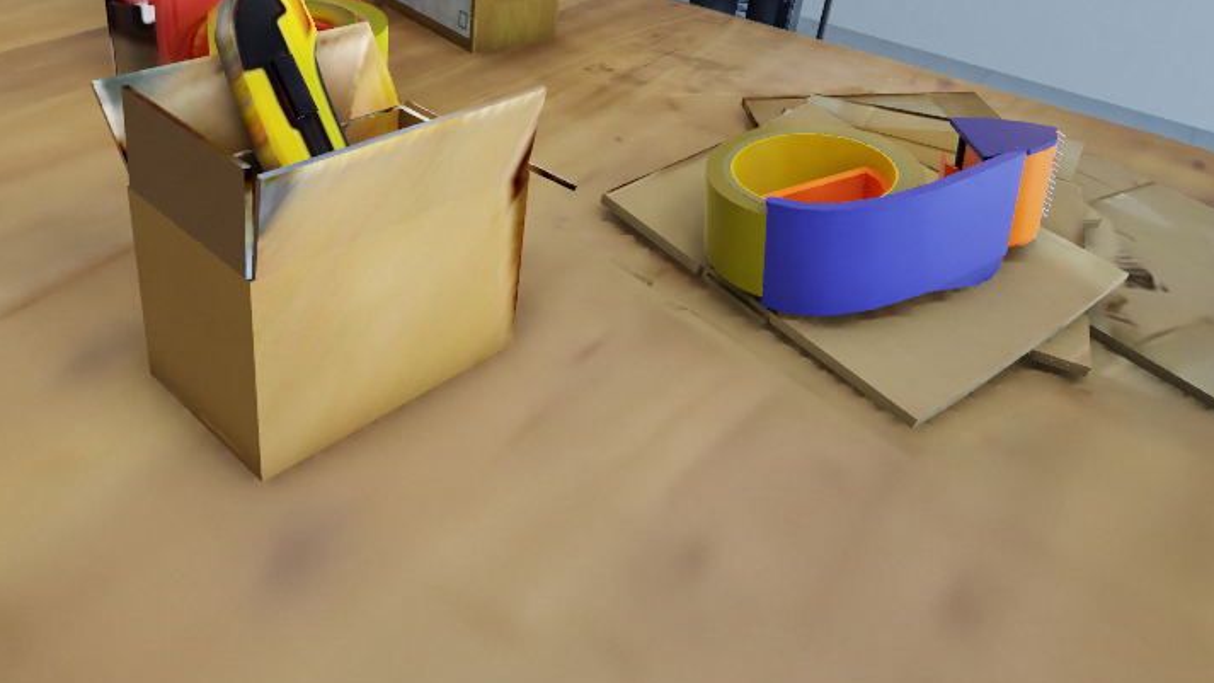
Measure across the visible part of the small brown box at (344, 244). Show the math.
Physical size ≈ 15.1 cm
Opposite edges: (139, 289), (526, 205)
Apparent size = √((526 − 139)² + (289 − 205)²) = 396 px
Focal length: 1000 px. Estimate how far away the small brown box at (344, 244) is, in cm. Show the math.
Depth = focal length × physical size / apparent size = 1000 × 15.1 / 396 = 38.1 cm
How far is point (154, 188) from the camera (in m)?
0.344
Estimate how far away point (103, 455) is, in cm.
36.1
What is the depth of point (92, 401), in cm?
38.5
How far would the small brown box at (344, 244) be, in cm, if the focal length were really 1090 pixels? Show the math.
Depth = focal length × physical size / apparent size = 1090 × 15.1 / 396 = 41.6 cm
